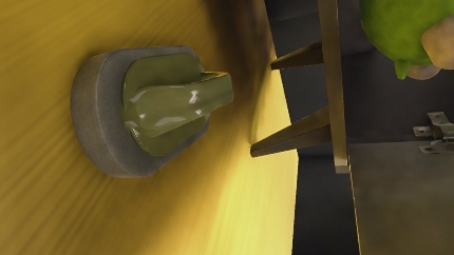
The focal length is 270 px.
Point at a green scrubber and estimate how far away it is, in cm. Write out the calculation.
Pixel: (114, 129)
Edge pixels: (70, 116), (217, 107)
Span in the image = sqrt((217 - 70)^2 + (116 - 107)^2) = 147 px
Real span: about 8.6 cm
Depth = focal length * real span / span in the image = 270 * 8.6 / 147 = 15.8 cm
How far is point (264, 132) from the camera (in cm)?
51.7
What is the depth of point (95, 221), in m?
0.156
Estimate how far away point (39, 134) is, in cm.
13.1
